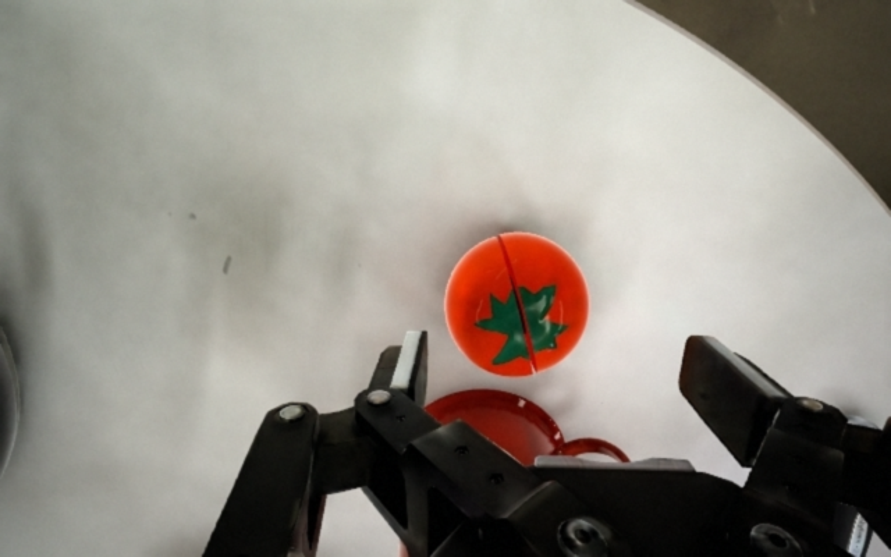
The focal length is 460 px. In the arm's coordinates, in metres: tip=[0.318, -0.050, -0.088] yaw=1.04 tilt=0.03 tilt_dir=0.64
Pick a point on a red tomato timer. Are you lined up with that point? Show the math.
Red tomato timer: at (545, 304)
Where the gripper would land: (542, 331)
Offset right in the image: about -0.001 m
Offset up in the image: about 0.011 m
Image right, in the arm's axes = (cos(yaw), sin(yaw)) = (cos(1.04), sin(1.04)) = (0.506, 0.862)
Image up, in the arm's axes = (-sin(yaw), cos(yaw)) = (-0.862, 0.506)
Move = offset right * image right + offset up * image up = -0.001 * (0.506, 0.862) + 0.011 * (-0.862, 0.506) = (-0.010, 0.005) m
Goal = tip + move = (0.318, -0.050) + (-0.010, 0.005) = (0.308, -0.045) m
Length of the move = sqrt((-0.010)^2 + 0.005^2) = 0.011 m
Lined up (within 0.02 m)? 0.011 < 0.02, so yes
